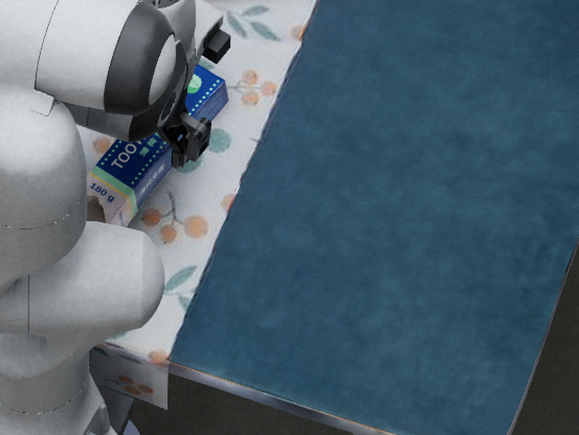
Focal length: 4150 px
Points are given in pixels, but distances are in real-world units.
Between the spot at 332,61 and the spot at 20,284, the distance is 0.7 meters.
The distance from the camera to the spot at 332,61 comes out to 4.5 meters.
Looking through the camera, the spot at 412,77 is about 4.5 meters away.
